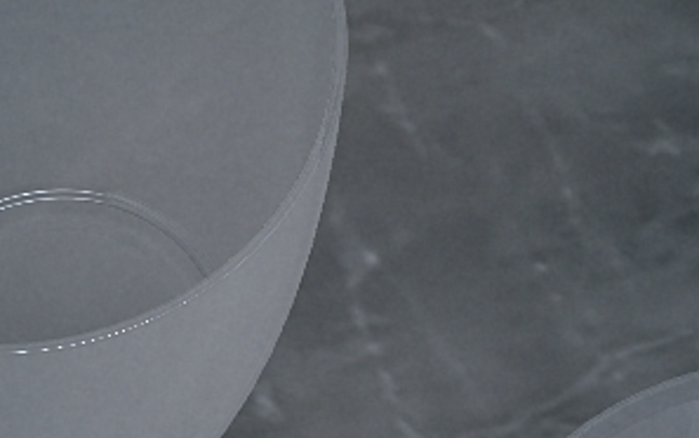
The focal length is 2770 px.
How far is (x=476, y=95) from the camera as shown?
42.1 cm

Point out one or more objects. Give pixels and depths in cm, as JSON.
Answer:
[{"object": "clear glass", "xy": [22, 22], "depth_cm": 37.6}]

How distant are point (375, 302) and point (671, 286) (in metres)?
0.044

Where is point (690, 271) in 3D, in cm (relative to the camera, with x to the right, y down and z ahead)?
(5.1, 0.8, 41.0)

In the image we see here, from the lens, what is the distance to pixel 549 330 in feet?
1.330

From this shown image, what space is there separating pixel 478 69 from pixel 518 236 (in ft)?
0.093

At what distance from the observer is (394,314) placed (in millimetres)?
405

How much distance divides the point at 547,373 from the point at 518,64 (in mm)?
50

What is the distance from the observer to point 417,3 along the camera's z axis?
1.400ft

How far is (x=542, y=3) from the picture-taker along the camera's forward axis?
42.8cm

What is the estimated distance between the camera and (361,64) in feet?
1.385

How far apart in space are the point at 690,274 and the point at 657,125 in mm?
25

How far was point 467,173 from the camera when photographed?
415 millimetres

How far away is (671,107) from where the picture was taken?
421 millimetres

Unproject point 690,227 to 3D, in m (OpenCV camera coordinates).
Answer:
(0.051, 0.001, 0.413)
